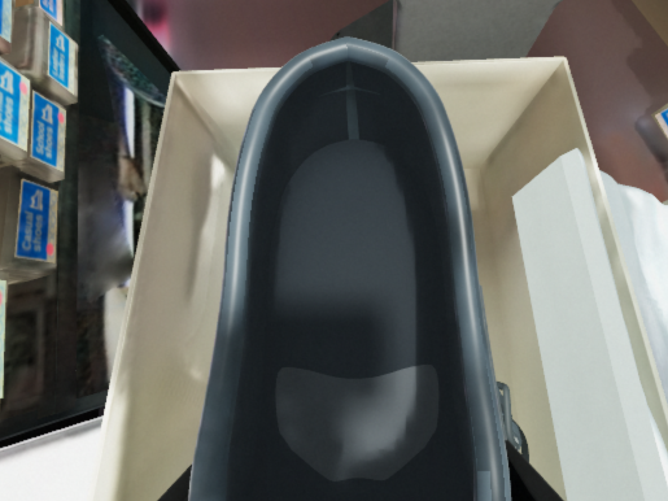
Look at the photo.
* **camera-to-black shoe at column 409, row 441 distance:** 11.1 centimetres.
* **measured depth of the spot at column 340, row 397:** 11.5 centimetres.
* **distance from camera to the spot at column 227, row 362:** 7.5 centimetres.
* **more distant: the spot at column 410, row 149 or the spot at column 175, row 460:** The spot at column 175, row 460.
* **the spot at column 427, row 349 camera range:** 11.3 centimetres.
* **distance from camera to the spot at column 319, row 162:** 12.7 centimetres.
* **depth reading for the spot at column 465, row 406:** 9.6 centimetres.
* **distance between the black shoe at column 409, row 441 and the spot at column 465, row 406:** 2.6 centimetres.
